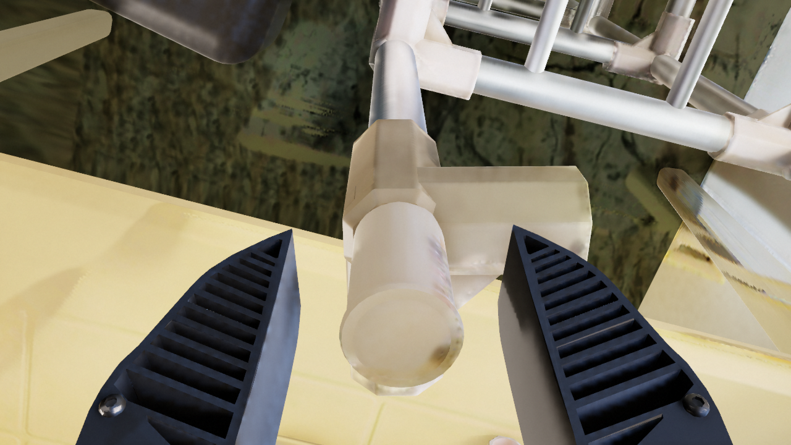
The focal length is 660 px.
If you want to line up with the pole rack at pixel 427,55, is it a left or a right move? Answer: right
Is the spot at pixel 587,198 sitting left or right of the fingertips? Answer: right
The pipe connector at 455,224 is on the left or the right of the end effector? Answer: right
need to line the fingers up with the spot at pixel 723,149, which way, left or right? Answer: right
